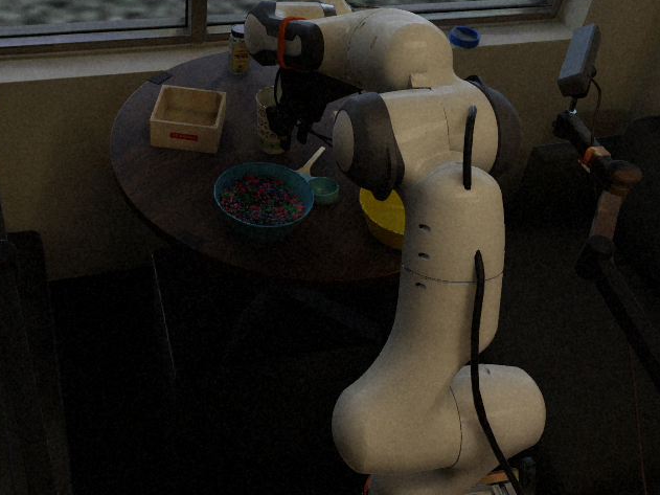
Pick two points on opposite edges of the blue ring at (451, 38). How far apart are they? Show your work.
Actual size: about 9.5 cm
Edges: (449, 33), (480, 41)
Size in the image = sqrt((480 - 449)^2 + (41 - 33)^2) = 32 px
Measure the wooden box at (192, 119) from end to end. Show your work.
Actual size: about 14.3 cm
Edges: (151, 114), (223, 123)
Size in the image = sqrt((223 - 151)^2 + (123 - 114)^2) = 73 px
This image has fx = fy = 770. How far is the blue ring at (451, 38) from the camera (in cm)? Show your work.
Depth = focal length * actual size / size in the image = 770 * 9.5 / 32 = 228.6 cm
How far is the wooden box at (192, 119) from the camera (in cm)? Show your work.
Depth = focal length * actual size / size in the image = 770 * 14.3 / 73 = 150.8 cm
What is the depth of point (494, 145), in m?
0.858
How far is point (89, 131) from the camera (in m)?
2.180
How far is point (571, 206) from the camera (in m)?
2.602
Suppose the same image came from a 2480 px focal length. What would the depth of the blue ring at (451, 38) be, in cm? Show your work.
Depth = focal length * actual size / size in the image = 2480 * 9.5 / 32 = 736.2 cm
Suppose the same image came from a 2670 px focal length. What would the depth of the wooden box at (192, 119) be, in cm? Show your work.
Depth = focal length * actual size / size in the image = 2670 * 14.3 / 73 = 523.0 cm
